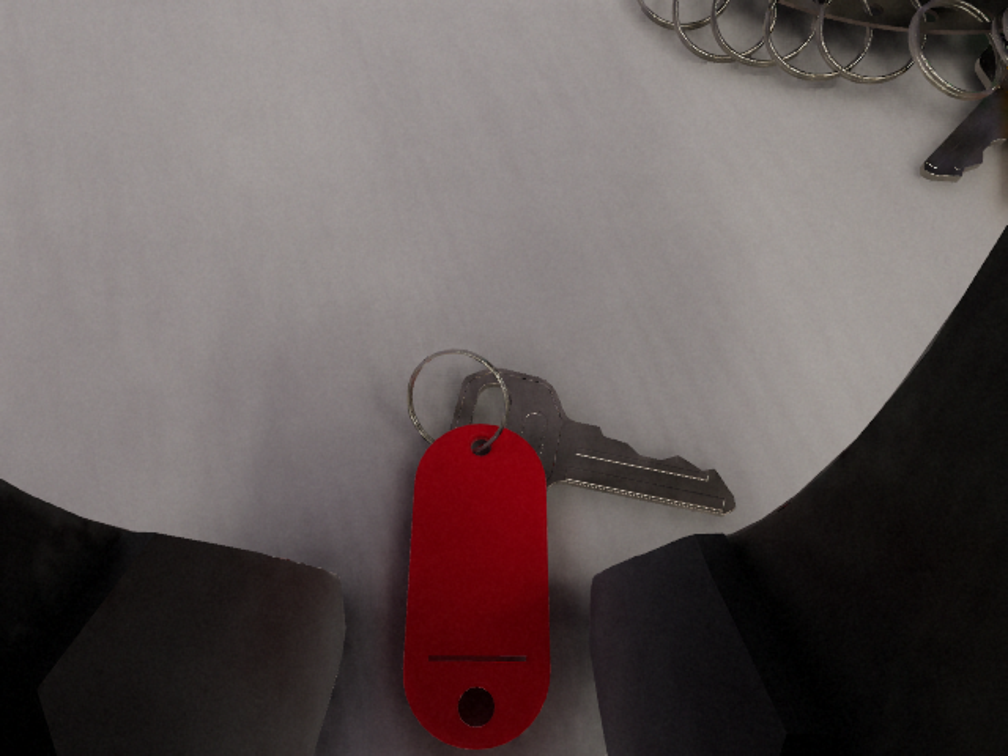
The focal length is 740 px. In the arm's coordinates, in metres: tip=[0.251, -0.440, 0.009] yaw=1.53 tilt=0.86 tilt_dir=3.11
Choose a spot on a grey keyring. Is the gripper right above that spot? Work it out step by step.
Grey keyring: pixel (969, 10)
Spot straight below the gripper: (468, 575)
Error right in the image ≈ 0.105 m
Error up in the image ≈ 0.117 m
Image right, in the arm's axes = (cos(yaw), sin(yaw)) = (cos(1.53), sin(1.53)) = (0.041, 0.999)
Image up, in the arm's axes = (-sin(yaw), cos(yaw)) = (-0.999, 0.041)
Move = error right · image right + error up · image up = 0.105 · (0.041, 0.999) + 0.117 · (-0.999, 0.041) = (-0.113, 0.110) m
Goal = tip + move = (0.251, -0.440) + (-0.113, 0.110) = (0.138, -0.330) m
Length of the move = √((-0.113)² + 0.110²) = 0.158 m
Lined up (within 0.02 m)? 0.158 ≥ 0.02, so no
